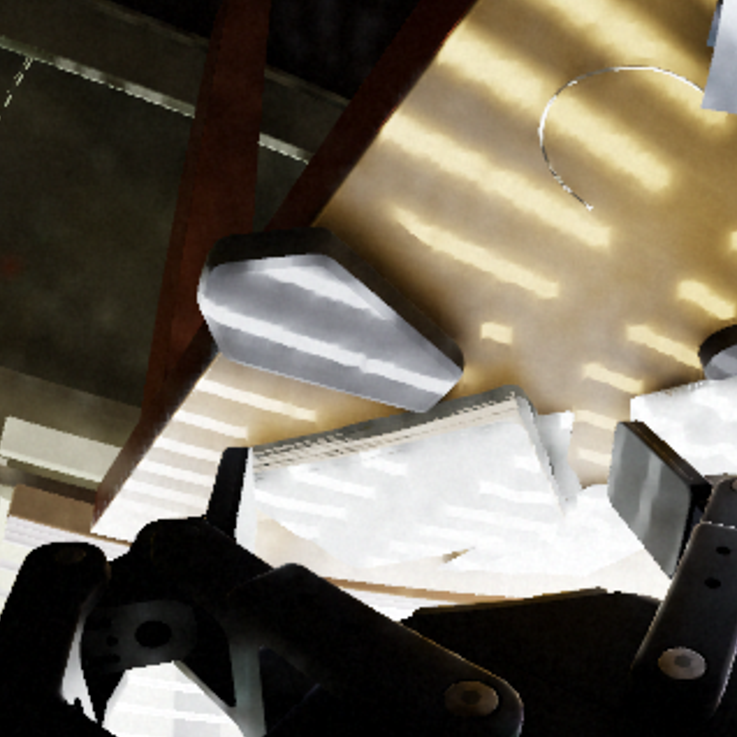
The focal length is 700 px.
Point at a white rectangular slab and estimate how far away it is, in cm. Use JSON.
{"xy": [478, 443], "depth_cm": 31.7}
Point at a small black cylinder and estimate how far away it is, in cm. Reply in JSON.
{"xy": [719, 362], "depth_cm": 28.3}
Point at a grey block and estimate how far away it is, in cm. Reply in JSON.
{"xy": [365, 330], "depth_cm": 25.3}
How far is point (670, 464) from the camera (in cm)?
12.4
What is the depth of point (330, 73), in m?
1.017
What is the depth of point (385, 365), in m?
0.270
